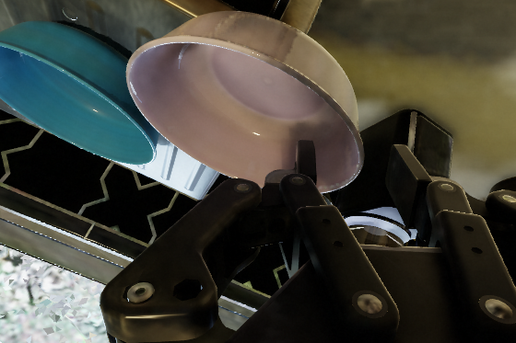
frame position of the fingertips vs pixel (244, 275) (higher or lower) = higher
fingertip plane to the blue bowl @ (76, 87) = 107 millimetres
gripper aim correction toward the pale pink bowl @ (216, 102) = 72 millimetres to the left, then 12 millimetres up
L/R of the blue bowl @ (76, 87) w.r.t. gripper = left
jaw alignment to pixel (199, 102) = 82 millimetres to the left, then 13 millimetres up
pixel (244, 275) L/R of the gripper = left
